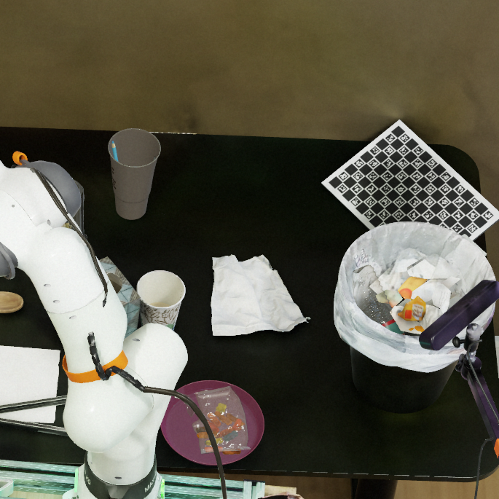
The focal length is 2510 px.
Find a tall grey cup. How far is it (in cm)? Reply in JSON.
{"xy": [135, 164], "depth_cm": 476.7}
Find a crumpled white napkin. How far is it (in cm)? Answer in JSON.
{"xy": [257, 297], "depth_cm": 467.6}
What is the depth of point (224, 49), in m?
4.75
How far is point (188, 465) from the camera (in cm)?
444.7
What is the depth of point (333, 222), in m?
4.81
